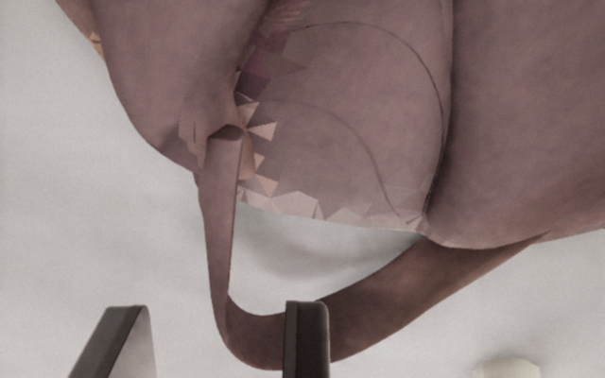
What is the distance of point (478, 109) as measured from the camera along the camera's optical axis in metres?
0.087

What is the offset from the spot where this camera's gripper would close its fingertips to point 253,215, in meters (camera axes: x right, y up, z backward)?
(0.002, 0.021, -0.040)

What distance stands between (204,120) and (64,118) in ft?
0.179

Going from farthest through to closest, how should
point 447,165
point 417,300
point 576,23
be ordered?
point 417,300 > point 447,165 > point 576,23

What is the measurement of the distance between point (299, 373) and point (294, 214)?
47 mm

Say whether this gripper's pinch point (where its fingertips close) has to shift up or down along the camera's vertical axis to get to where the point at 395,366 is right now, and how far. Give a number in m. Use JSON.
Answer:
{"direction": "down", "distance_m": 0.030}

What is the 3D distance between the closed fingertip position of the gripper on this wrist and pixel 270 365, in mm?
42

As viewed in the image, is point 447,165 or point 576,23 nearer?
point 576,23

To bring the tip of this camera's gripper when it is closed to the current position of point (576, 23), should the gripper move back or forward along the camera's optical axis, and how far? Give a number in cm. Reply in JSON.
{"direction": "back", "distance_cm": 2.4}

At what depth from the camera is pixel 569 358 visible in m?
0.165

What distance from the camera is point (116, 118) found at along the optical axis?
4.85 inches

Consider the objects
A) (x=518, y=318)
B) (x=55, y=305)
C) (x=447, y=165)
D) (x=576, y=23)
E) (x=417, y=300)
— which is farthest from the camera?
(x=55, y=305)

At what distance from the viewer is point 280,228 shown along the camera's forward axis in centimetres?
14.1

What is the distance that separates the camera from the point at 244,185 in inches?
4.51

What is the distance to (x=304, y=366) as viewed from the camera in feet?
0.253

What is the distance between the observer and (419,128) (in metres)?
0.099

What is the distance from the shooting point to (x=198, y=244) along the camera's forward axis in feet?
0.492

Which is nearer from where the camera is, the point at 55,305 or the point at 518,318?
the point at 518,318

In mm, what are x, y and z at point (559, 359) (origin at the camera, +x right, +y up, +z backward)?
(78, -52, -166)

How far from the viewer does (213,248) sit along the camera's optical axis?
0.100 meters

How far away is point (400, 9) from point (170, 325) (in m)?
0.134

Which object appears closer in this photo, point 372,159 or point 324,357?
point 324,357

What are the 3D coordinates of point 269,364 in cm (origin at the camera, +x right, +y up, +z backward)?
(-0.8, -4.4, -13.8)

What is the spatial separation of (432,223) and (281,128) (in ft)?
0.118

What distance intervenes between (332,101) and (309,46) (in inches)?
0.44

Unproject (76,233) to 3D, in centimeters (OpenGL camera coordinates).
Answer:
(-6.3, -1.3, -15.3)
